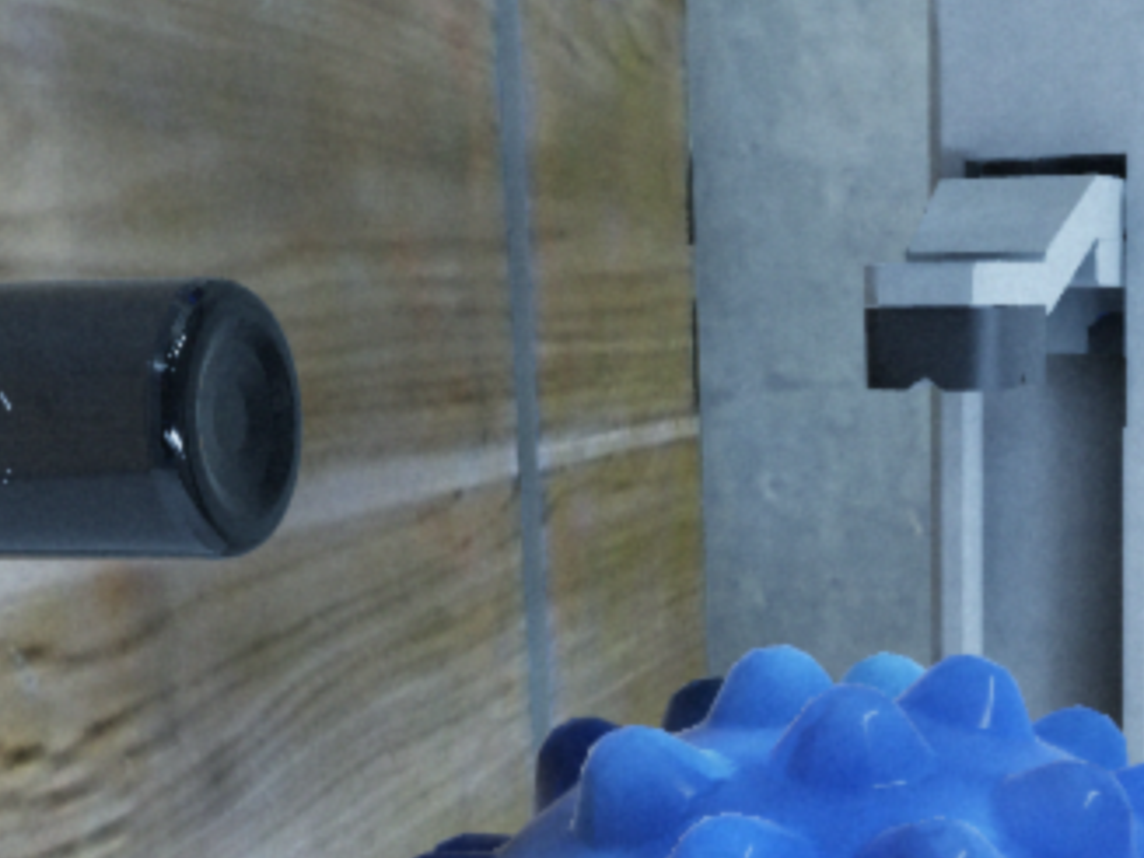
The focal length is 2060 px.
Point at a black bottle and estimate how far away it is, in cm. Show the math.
Position in the image: (92, 464)
Opposite edges: (127, 276), (127, 560)
Apparent span = 560 - 276 = 284 px
Physical span: about 4.5 cm
Depth = focal length * physical span / apparent span = 2060 * 4.5 / 284 = 32.6 cm
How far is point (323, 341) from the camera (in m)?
0.54
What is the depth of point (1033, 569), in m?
0.29
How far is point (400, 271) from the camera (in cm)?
58.9
